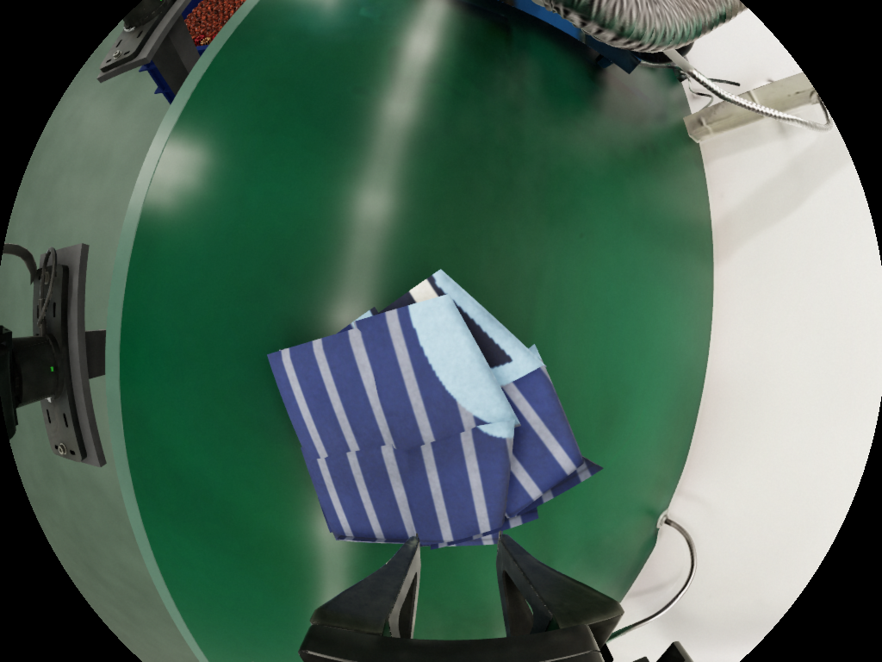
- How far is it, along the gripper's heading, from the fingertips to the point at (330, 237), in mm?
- 108 millimetres.
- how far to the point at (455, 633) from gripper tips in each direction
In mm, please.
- Right by 11 millimetres, down by 317 millimetres, forward by 143 millimetres.
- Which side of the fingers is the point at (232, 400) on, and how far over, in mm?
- Left by 174 millimetres.
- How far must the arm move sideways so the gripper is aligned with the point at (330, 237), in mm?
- Left by 93 millimetres.
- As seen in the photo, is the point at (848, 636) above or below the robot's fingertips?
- Below.
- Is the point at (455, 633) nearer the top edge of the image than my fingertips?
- No.
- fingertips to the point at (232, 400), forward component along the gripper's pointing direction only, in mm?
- 85 millimetres.
